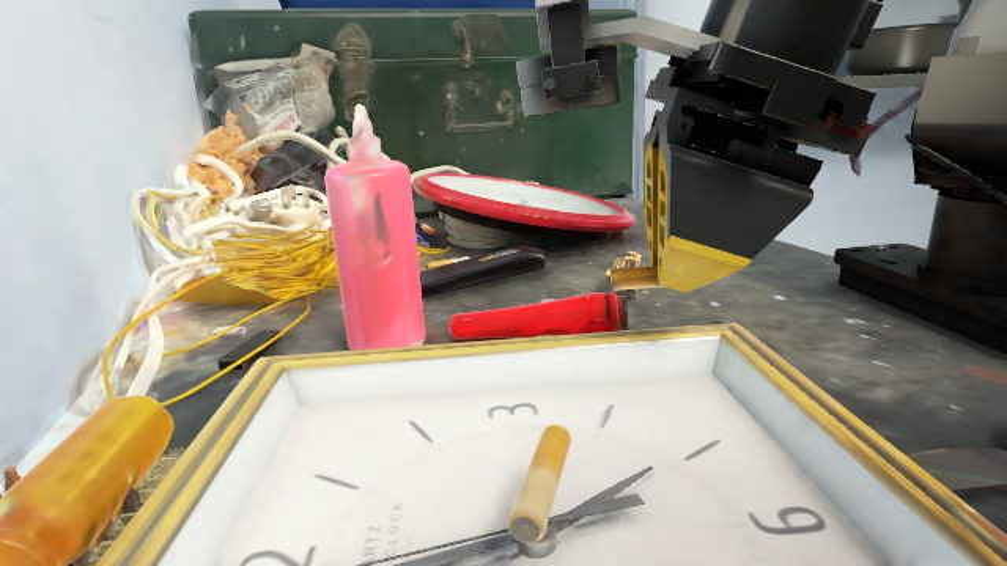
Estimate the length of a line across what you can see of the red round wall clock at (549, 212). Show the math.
Actual size: about 24.0 cm
Opposite edges: (415, 190), (632, 226)
Size in pixels = sqrt((632 - 415)^2 + (226 - 190)^2) = 220 px
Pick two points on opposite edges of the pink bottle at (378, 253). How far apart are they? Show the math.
Actual size: about 5.2 cm
Opposite edges: (335, 258), (416, 250)
Size in pixels = sqrt((416 - 335)^2 + (258 - 250)^2) = 81 px
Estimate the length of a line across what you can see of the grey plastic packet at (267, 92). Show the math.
Actual size: about 14.7 cm
Opposite edges: (209, 97), (328, 87)
Size in pixels = sqrt((328 - 209)^2 + (97 - 87)^2) = 119 px
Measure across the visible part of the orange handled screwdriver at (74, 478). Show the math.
Actual size: about 3.2 cm
Opposite edges: (50, 452), (110, 516)
Size in pixels = sqrt((110 - 50)^2 + (516 - 452)^2) = 88 px
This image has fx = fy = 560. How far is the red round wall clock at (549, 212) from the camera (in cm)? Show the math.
Depth = focal length * actual size / size in pixels = 560 * 24.0 / 220 = 61.1 cm
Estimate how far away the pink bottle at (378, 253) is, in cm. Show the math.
Depth = focal length * actual size / size in pixels = 560 * 5.2 / 81 = 36.0 cm
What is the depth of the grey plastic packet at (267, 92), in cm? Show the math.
Depth = focal length * actual size / size in pixels = 560 * 14.7 / 119 = 69.2 cm
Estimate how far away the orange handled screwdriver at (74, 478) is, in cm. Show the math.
Depth = focal length * actual size / size in pixels = 560 * 3.2 / 88 = 20.4 cm
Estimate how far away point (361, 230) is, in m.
0.34
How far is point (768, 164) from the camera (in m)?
0.22
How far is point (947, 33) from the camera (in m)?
1.34
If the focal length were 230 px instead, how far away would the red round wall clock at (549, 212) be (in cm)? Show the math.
Depth = focal length * actual size / size in pixels = 230 * 24.0 / 220 = 25.1 cm
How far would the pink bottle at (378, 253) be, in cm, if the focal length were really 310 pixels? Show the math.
Depth = focal length * actual size / size in pixels = 310 * 5.2 / 81 = 19.9 cm
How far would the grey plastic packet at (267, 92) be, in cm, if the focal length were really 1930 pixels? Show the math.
Depth = focal length * actual size / size in pixels = 1930 * 14.7 / 119 = 238.4 cm
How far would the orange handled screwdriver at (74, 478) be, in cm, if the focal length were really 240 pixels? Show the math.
Depth = focal length * actual size / size in pixels = 240 * 3.2 / 88 = 8.7 cm
